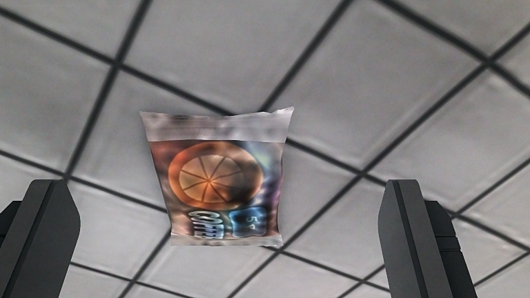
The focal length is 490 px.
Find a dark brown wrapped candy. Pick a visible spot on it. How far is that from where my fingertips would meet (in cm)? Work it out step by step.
Where the fingertips would meet: at (228, 183), depth ≈ 13.8 cm
Dark brown wrapped candy: at (221, 167), depth ≈ 13.6 cm
Forward = object depth - fingertip depth = 13.6 - 13.8 = -0.2 cm
Right of the fingertips ≈ -0.2 cm
Down from the fingertips ≈ -0.5 cm
Total distance = √(forward² + right² + down²) = √((-0.2)² + (-0.2)² + (-0.5)²) = 0.6 cm
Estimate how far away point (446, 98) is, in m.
0.126
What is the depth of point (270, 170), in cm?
13.8
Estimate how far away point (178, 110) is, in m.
0.131
